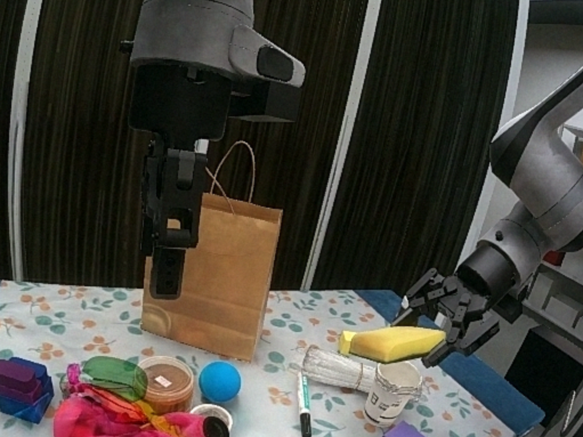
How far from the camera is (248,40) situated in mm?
240

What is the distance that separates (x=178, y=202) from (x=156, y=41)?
0.111m

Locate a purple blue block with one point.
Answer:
(14, 379)

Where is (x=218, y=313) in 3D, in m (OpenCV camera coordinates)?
(-0.121, 0.158, 0.596)

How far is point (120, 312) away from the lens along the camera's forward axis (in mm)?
658

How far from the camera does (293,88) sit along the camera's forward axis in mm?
255

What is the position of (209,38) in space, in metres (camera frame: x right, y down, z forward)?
(-0.053, -0.119, 0.222)

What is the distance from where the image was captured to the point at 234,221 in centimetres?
56.4

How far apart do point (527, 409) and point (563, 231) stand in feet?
1.546

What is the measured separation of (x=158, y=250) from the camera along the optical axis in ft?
0.773

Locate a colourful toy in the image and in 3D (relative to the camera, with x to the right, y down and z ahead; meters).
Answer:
[118,389], at (-0.203, 0.203, 0.373)

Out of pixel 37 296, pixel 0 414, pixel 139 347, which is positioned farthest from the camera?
pixel 37 296

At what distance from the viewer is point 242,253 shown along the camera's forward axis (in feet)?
1.858

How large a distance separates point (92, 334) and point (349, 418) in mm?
459

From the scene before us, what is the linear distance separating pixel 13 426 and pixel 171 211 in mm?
395

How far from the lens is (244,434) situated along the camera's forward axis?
453 mm

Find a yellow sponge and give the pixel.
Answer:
[411, 344]

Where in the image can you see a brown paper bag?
(240, 259)

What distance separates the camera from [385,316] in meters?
0.900

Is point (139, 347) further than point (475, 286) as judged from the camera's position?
Yes

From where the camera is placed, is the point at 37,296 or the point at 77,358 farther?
the point at 37,296
